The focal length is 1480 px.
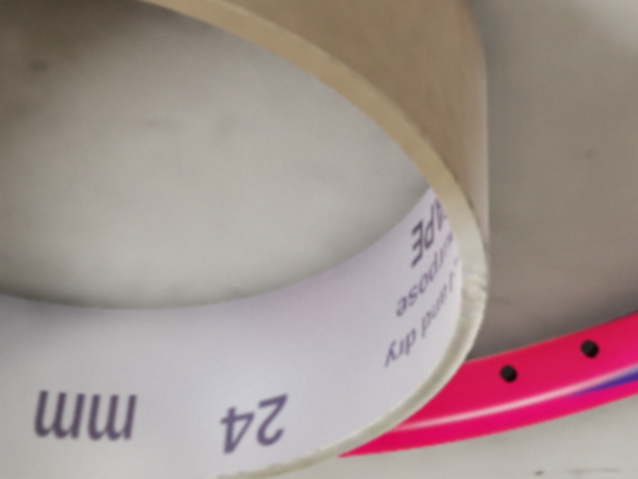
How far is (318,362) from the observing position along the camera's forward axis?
16.6 centimetres

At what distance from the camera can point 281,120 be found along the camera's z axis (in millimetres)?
153

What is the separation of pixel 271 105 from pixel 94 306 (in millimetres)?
44

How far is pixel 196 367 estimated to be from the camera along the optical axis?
17.5cm

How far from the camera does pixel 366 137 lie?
6.09 inches

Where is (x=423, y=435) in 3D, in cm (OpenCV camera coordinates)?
(1.3, 2.5, 18.4)

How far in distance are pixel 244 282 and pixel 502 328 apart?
0.107ft

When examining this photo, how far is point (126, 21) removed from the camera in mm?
143

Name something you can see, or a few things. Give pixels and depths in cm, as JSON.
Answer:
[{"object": "masking tape roll", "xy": [240, 376], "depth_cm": 17.2}]

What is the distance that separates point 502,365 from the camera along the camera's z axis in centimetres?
18.2

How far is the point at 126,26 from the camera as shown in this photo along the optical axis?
14.4cm

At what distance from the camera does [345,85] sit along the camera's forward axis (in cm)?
11.2

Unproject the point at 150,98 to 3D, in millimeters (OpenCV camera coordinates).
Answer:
(-17, -14, 152)
